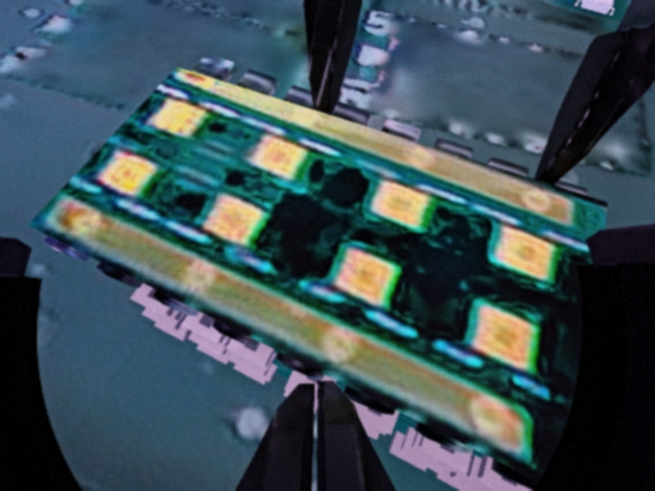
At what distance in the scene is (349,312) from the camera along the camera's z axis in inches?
4.46

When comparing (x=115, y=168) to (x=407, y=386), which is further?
(x=115, y=168)

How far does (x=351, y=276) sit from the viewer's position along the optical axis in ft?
0.389

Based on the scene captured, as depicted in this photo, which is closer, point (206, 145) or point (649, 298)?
point (649, 298)

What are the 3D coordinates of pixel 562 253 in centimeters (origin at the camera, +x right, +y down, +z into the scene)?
(7.7, 0.3, 12.4)

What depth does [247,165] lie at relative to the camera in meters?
0.138

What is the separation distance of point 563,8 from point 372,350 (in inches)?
12.98

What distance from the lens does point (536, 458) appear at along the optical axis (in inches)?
3.82

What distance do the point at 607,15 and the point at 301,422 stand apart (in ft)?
1.212

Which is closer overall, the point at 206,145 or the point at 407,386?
the point at 407,386

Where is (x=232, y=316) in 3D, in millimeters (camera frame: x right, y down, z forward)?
(-28, 21, 112)

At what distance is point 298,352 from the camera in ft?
0.353

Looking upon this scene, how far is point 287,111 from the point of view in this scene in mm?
150

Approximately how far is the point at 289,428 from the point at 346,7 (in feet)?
0.427

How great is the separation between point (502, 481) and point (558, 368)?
0.038 metres

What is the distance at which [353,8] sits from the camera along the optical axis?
0.454ft

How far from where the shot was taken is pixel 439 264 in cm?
12.2
